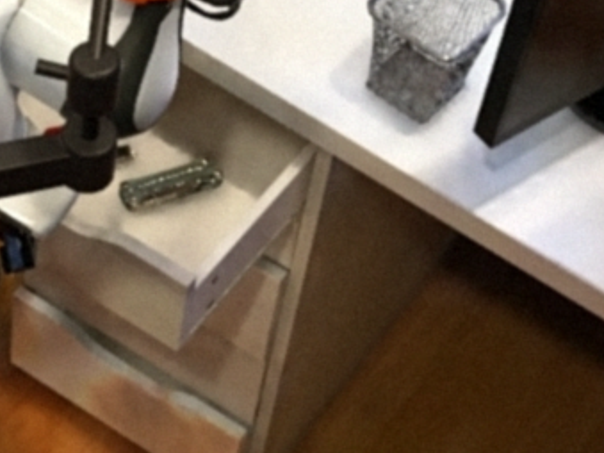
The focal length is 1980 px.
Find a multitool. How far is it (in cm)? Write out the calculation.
Location: (150, 193)
Opposite edges: (119, 198), (220, 170)
Span in the image = sqrt((220 - 119)^2 + (198 - 170)^2) = 105 px
Actual span: about 10.0 cm
Depth = focal length * actual span / span in the image = 1980 * 10.0 / 105 = 188.6 cm
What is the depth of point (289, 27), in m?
1.829
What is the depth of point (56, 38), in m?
1.427
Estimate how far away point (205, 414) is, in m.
2.226
